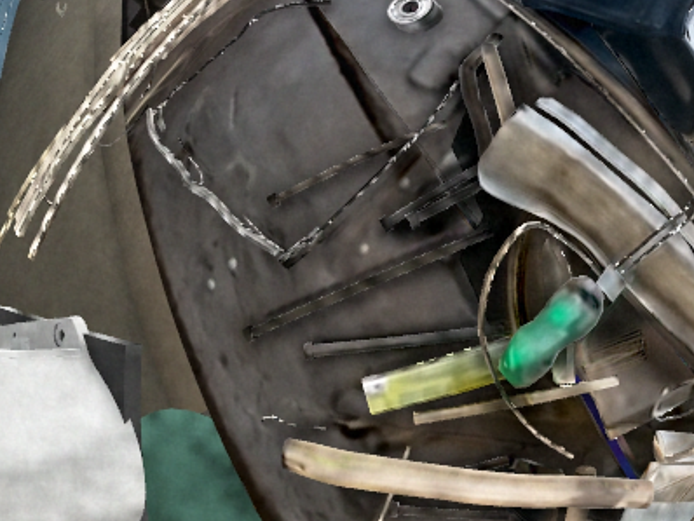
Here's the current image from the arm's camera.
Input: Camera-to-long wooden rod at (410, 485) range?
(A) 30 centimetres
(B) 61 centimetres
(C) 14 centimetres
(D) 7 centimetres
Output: C
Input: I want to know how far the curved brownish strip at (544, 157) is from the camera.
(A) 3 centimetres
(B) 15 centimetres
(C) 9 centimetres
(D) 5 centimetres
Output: B
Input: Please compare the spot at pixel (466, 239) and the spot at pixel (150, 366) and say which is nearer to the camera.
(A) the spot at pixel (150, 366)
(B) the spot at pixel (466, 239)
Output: B
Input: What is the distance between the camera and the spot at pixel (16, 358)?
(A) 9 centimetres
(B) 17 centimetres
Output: B
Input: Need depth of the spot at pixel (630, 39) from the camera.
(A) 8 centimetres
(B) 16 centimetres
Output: B
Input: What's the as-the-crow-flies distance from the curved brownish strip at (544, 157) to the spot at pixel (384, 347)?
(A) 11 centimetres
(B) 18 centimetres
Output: A
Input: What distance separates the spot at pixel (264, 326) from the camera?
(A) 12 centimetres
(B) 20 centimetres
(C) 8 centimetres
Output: B
